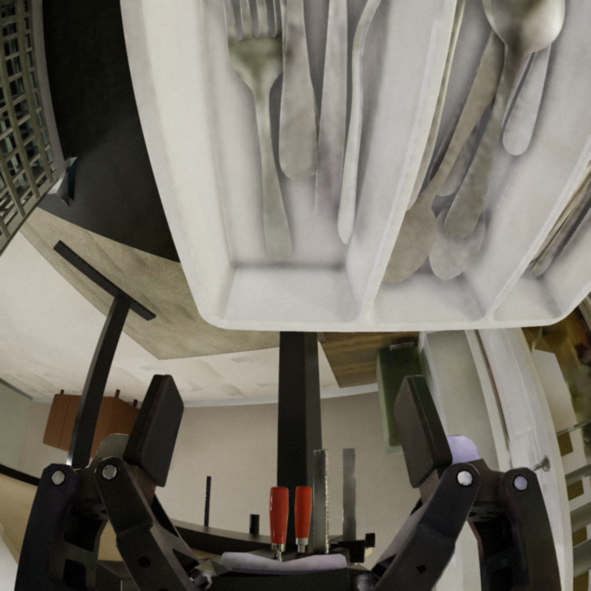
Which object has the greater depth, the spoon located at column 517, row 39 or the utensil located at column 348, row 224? utensil
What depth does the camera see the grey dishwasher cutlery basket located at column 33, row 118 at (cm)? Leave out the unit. 8.5
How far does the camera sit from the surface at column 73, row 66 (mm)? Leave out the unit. 90
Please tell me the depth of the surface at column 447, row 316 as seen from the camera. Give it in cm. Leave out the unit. 18.6
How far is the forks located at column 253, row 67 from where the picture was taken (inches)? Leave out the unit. 4.0
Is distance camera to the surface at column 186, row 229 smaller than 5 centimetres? No.
